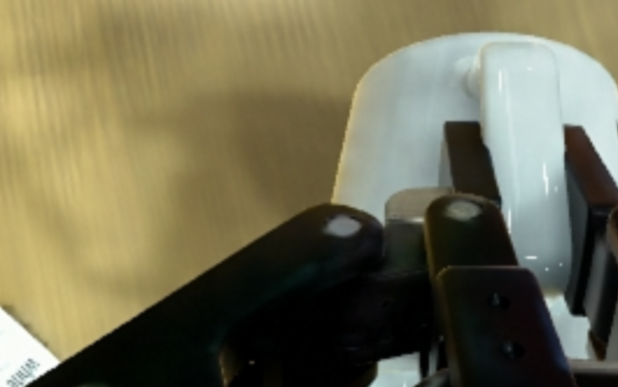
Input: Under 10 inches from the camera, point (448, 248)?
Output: Yes.
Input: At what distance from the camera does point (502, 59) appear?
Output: Around 6 inches.
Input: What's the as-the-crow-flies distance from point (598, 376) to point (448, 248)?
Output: 1 inch
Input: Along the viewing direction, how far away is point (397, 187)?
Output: Somewhere near 8 inches.
